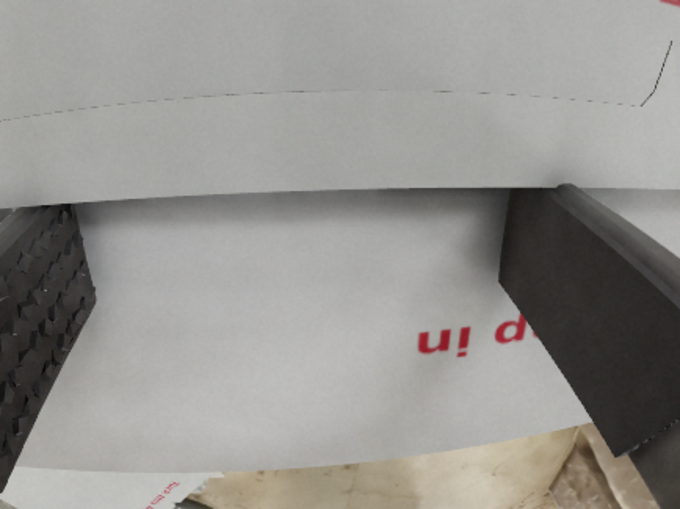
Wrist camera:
1. Depth reading at the point at (473, 351)?
112mm
2. Give me the depth of the point at (11, 160).
67mm
3. Kindly provide the distance between the point at (448, 500) and the point at (503, 220).
1526mm
4. Roughly how far is the point at (544, 478) from the point at (473, 351) in the actual scene?
1595mm
5. Which is closer to where the photo was taken from, the point at (503, 220) or the point at (544, 478)?
The point at (503, 220)
6. The point at (141, 216) and the point at (11, 160): distance?
27mm
7. Which one is more in the foreground, the point at (505, 428) or the point at (141, 216)?
The point at (141, 216)
8. How far into the scene is the point at (448, 500), counting from the camera?
1383mm
